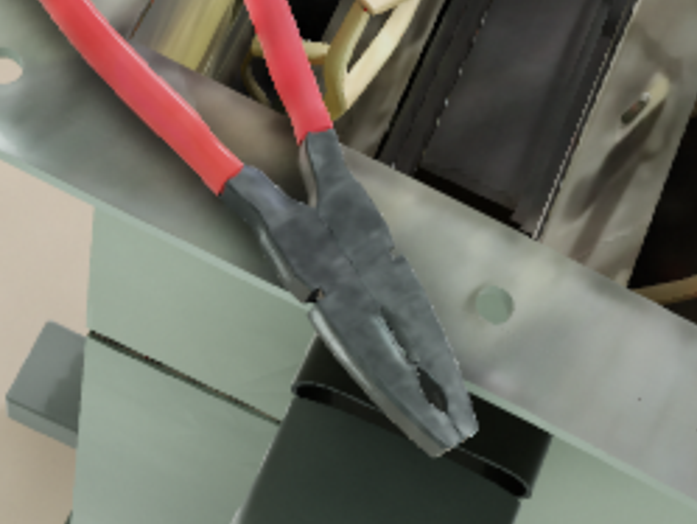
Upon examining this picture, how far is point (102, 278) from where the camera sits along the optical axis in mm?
594

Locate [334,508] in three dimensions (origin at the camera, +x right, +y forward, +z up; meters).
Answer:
(-0.005, 0.491, -0.083)

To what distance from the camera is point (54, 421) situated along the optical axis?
1.12 meters

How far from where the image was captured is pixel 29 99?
40.5 cm

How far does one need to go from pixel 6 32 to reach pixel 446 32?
27.0 cm

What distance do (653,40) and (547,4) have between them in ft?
0.17

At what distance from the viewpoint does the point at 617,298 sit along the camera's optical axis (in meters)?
0.43

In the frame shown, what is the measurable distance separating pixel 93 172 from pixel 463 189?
22.3 centimetres

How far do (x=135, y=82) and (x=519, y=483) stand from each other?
21.0cm

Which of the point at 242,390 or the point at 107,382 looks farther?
the point at 107,382

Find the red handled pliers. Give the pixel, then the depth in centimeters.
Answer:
[362,270], 39.5 centimeters

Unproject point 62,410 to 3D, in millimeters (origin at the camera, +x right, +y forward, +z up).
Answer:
(-221, 1122, -115)

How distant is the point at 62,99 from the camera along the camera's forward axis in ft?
1.34

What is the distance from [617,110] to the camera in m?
0.63

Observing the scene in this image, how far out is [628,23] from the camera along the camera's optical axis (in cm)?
64.5

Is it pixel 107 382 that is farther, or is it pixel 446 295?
pixel 107 382

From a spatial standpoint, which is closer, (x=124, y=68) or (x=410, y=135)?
(x=124, y=68)

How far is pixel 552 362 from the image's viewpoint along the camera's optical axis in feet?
1.36
